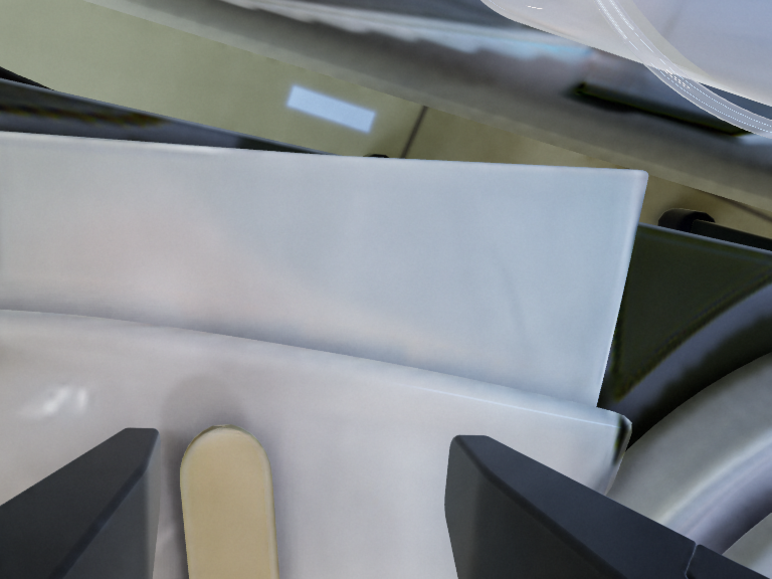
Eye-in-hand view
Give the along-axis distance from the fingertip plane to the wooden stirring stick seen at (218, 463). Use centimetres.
~2.4 cm.

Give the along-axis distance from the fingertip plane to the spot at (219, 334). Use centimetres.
~4.8 cm.

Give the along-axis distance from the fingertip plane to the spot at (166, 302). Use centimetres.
~4.8 cm.

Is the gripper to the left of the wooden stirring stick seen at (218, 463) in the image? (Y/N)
N.

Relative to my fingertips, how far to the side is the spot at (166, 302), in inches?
Left 0.8 in.

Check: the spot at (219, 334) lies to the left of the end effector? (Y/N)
Y.

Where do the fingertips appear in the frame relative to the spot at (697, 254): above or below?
Below.

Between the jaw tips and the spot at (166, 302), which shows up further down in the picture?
The jaw tips.

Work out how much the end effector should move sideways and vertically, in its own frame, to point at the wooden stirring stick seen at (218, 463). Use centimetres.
Left 1.1 cm; down 1.1 cm.

